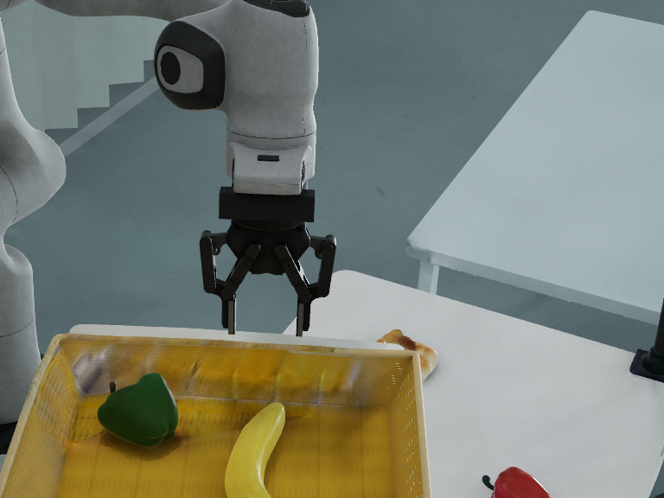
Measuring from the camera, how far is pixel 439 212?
8.669ft

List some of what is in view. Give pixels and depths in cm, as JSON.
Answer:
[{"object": "green bell pepper", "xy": [127, 409], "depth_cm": 148.9}, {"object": "yellow banana", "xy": [264, 429], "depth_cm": 149.9}]

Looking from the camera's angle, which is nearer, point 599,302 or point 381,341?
point 381,341

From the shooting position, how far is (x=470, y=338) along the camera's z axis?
2.316 m

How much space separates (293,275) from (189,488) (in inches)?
9.24

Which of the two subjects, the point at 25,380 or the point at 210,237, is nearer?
the point at 210,237

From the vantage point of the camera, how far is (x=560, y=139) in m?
2.912

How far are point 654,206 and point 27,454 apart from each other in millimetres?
1566

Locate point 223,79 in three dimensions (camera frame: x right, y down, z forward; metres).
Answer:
(-0.104, -0.162, 1.431)

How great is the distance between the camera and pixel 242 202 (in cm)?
140.5

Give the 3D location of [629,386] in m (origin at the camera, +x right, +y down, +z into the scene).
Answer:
(0.446, 0.206, 2.231)

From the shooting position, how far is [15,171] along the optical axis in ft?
6.261

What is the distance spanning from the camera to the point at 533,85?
3120 millimetres

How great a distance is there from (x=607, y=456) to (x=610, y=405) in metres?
0.121

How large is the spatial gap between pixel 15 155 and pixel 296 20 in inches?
24.98

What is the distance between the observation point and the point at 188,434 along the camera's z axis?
5.069 ft

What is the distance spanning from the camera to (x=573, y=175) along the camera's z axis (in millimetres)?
2787

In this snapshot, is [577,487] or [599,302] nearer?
[577,487]
